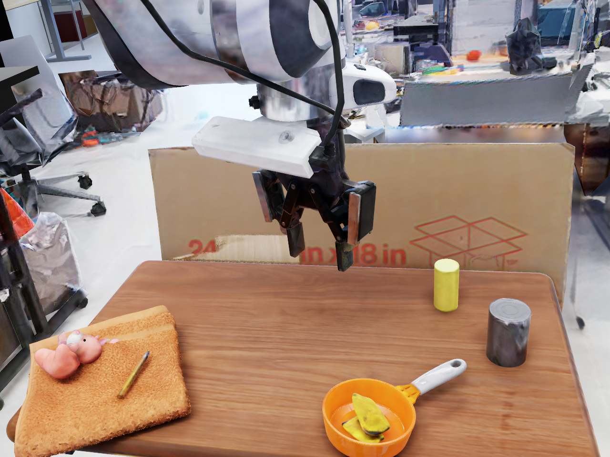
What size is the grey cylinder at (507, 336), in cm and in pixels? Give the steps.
Actual span ≈ 7.5 cm
Opposite edges: (506, 367), (510, 298)
Apparent span = √((510 − 506)² + (367 − 298)²) = 69 px
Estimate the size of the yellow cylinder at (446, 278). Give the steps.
Actual span ≈ 6.6 cm
Opposite edges: (446, 259), (446, 311)
Apparent span = 311 − 259 = 52 px
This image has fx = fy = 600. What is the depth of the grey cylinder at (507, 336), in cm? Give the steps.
Depth = focal length × actual span ÷ apparent span = 600 × 7.5 ÷ 69 = 65.2 cm
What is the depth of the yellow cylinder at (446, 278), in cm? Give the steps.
Depth = focal length × actual span ÷ apparent span = 600 × 6.6 ÷ 52 = 76.2 cm
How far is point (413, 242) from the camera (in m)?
0.86
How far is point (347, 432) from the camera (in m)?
0.58
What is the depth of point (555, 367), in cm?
64.0
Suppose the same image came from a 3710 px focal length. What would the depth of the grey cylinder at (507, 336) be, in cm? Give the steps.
Depth = focal length × actual span ÷ apparent span = 3710 × 7.5 ÷ 69 = 403.3 cm
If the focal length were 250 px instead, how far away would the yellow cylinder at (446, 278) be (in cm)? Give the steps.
Depth = focal length × actual span ÷ apparent span = 250 × 6.6 ÷ 52 = 31.7 cm
